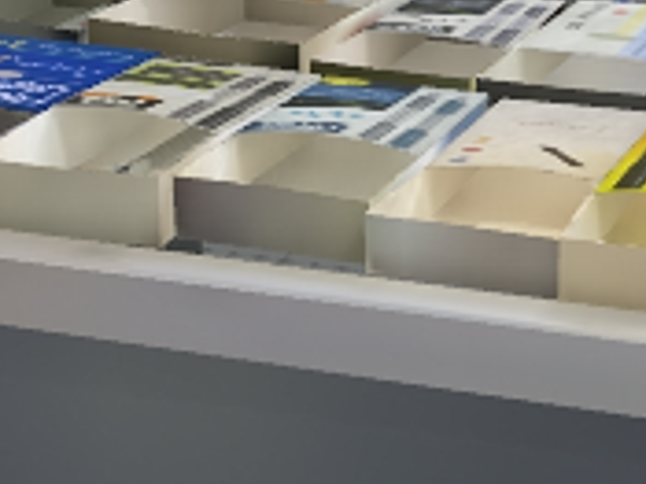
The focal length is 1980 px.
farthest of pixel 370,216 and pixel 341,145: Pixel 341,145.
farthest of pixel 485,5 and pixel 311,101: Pixel 485,5.
estimated depth of pixel 566,131: 28in.
